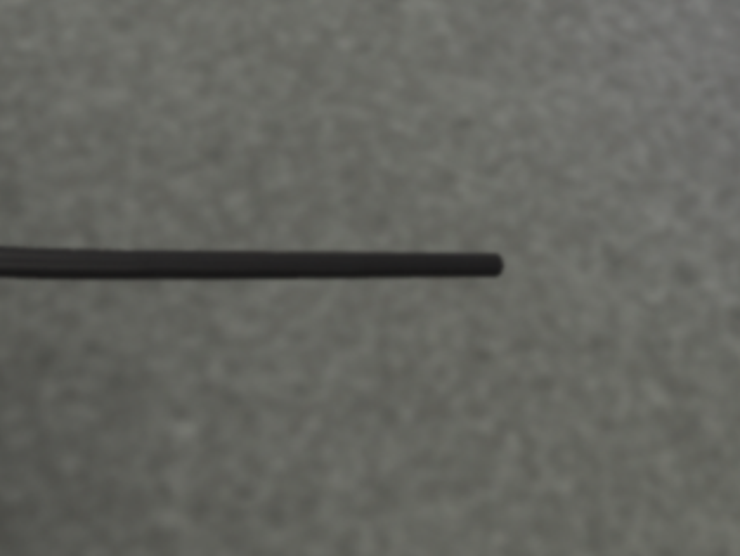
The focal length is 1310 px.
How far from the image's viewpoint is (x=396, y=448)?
3.372ft

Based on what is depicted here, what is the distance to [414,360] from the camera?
1.06 meters

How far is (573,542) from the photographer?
1.03 meters

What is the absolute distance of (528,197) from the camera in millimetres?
1132

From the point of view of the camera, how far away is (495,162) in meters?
1.14

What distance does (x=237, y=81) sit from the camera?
1.12 metres

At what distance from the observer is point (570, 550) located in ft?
3.37

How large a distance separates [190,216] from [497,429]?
0.992ft

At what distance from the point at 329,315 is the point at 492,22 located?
32.4cm

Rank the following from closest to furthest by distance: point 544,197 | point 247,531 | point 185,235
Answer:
point 247,531 < point 185,235 < point 544,197

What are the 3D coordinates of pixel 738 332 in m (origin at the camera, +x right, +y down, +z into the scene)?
(0.310, 0.046, 1.123)

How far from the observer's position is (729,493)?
3.506 feet

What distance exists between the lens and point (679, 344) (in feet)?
3.64

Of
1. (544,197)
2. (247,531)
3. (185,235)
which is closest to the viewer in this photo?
(247,531)

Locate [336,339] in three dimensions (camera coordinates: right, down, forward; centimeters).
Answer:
(-2.7, 4.9, 105.1)

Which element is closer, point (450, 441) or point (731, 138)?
point (450, 441)

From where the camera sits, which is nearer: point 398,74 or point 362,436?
point 362,436

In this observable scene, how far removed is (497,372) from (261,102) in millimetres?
303

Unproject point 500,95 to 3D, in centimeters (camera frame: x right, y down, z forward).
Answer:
(11.4, -15.9, 116.3)

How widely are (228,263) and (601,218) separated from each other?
0.89 metres

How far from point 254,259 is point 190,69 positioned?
863mm

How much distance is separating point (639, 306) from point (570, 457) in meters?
0.15

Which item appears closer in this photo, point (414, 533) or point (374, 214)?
point (414, 533)
